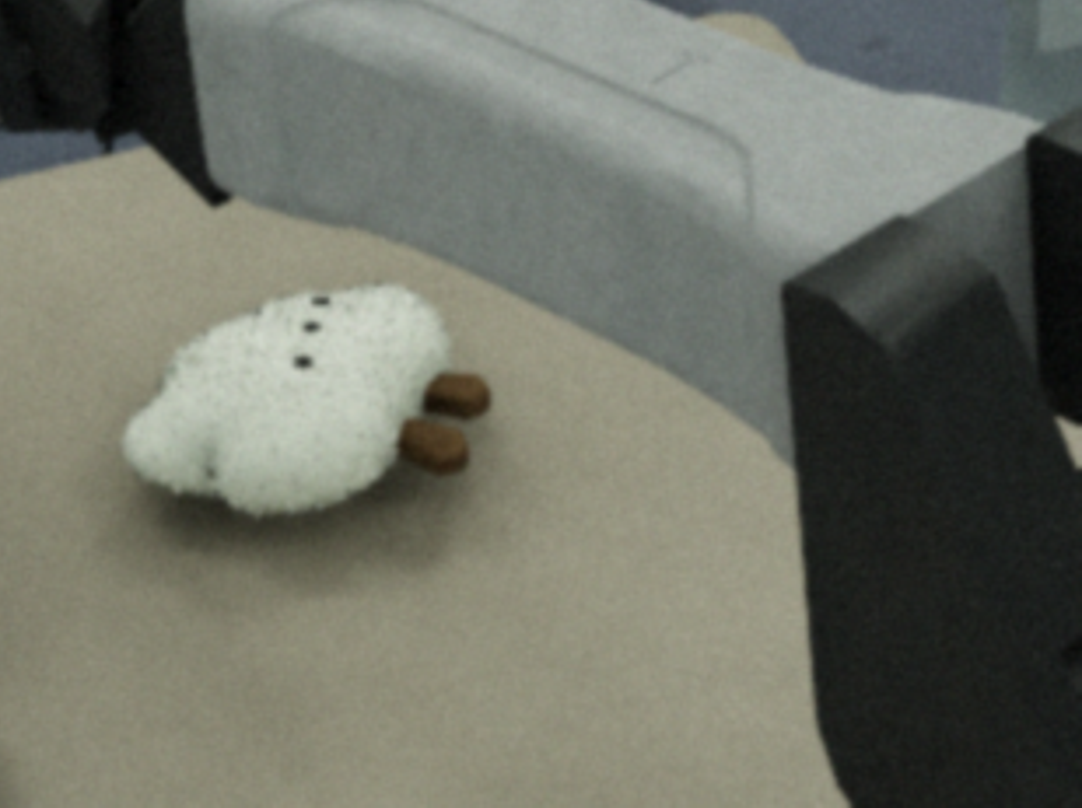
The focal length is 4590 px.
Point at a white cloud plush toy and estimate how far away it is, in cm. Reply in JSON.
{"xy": [295, 358], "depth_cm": 139.4}
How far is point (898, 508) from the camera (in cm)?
79.2
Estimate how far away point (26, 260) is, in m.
1.524
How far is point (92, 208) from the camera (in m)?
1.546
